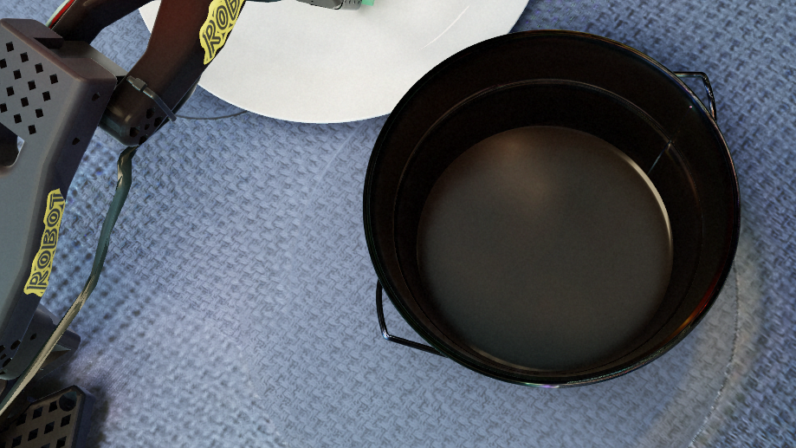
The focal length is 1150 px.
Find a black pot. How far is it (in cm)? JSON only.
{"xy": [547, 188], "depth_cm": 61.3}
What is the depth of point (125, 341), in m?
0.62
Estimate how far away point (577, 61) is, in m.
0.56
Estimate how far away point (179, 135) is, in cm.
65.4
